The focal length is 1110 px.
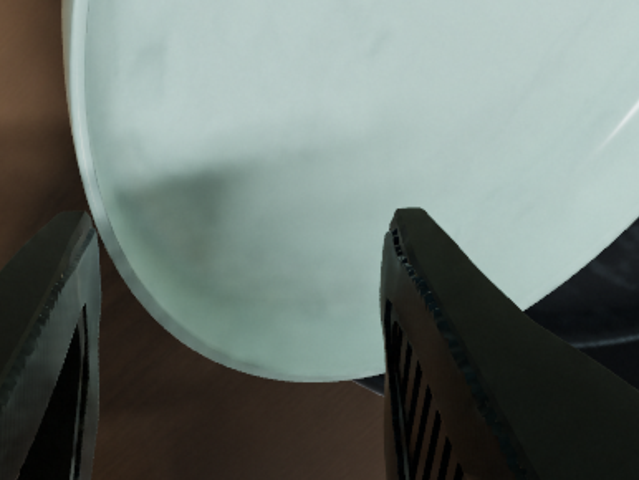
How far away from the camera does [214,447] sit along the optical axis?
304 mm

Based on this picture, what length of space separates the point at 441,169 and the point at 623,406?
0.525ft

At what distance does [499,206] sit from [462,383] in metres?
0.177

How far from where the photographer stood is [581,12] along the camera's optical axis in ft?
0.802

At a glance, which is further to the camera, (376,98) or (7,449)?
(376,98)

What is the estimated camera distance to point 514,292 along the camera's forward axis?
264 millimetres

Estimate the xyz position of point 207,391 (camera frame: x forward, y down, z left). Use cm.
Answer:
(28.8, 3.9, 2.9)

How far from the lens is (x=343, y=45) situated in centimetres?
20.5

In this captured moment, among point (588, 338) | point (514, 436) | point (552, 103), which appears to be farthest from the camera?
point (588, 338)

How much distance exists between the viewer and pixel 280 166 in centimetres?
21.4

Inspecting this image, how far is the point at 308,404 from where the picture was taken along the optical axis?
31.1cm

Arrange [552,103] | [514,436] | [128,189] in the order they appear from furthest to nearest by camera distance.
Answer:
[552,103]
[128,189]
[514,436]

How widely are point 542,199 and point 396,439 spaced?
0.155 meters

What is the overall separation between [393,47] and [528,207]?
0.244ft

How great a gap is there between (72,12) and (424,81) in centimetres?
9.7

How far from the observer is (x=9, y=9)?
196 mm

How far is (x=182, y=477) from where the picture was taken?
0.306 metres

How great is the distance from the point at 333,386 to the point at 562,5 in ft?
0.411

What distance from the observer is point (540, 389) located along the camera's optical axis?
0.090m

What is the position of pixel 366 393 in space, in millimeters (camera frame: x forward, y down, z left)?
(321, 43, -13)

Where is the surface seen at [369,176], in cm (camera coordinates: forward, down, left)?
(23.2, -1.3, -1.0)

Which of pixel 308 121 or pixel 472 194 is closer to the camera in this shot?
pixel 308 121
